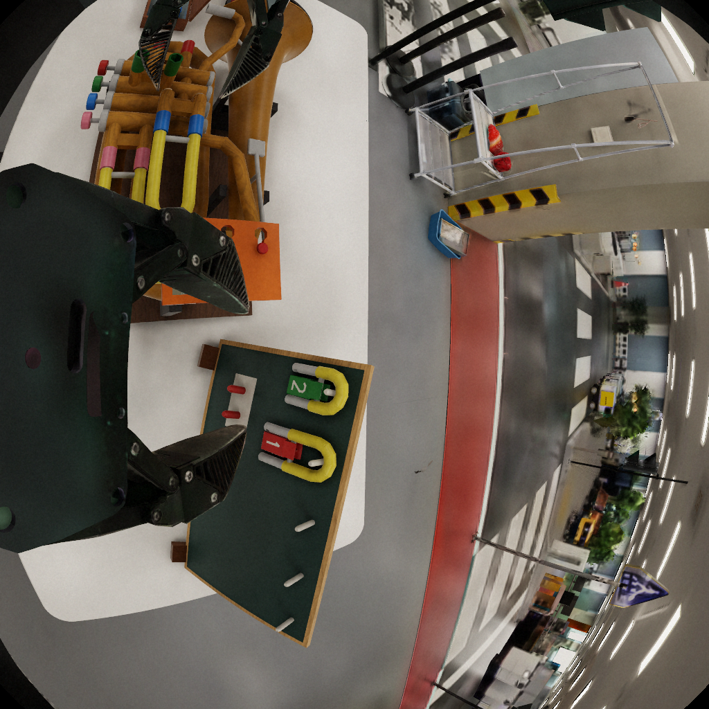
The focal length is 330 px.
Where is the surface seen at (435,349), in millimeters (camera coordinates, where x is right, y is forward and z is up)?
(513, 2079, 29)

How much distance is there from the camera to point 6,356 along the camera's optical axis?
0.038 metres

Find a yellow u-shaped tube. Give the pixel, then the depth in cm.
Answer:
(337, 399), 30.3 cm

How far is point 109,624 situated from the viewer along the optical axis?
2.622 feet

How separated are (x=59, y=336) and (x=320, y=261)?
1.608 feet

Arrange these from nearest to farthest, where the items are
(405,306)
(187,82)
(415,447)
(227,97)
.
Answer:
(187,82)
(227,97)
(405,306)
(415,447)

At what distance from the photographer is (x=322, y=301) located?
52.8cm

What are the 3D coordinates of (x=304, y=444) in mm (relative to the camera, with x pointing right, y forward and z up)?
(-50, 320, -90)

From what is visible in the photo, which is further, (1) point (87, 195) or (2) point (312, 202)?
(2) point (312, 202)

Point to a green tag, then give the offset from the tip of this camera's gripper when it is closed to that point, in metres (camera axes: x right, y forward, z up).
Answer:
(299, 386), offset (0.012, 0.129, -0.022)

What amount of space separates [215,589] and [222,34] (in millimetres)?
758

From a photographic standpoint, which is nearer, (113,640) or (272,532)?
(272,532)

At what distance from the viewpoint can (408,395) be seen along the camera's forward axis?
1924mm

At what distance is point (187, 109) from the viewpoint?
22.6 cm

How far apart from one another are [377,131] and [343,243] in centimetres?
158.3

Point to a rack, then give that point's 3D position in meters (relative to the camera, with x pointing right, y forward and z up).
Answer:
[436,169], at (0.483, 1.719, 1.087)

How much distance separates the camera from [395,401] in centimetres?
185.3

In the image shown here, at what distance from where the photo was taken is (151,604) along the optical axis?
0.338 metres

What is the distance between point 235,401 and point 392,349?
1474mm

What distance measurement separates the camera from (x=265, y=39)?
0.188 meters
